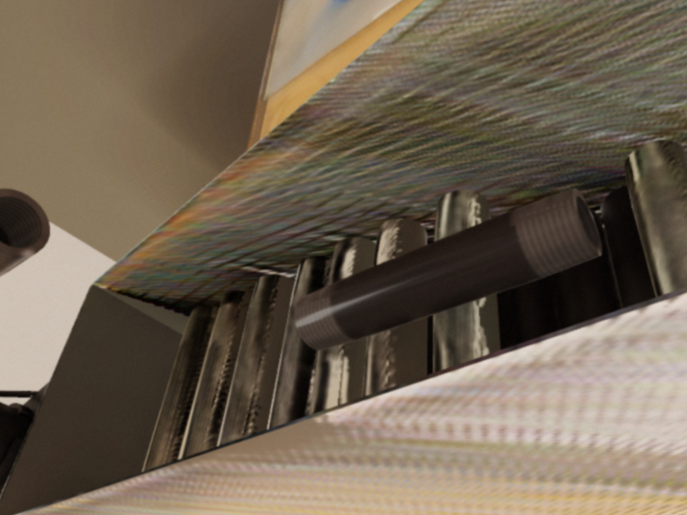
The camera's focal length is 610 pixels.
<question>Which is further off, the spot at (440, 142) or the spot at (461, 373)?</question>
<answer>The spot at (440, 142).</answer>
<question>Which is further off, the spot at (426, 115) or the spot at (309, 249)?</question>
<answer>The spot at (309, 249).</answer>
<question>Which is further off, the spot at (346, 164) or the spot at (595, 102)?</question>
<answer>The spot at (346, 164).</answer>
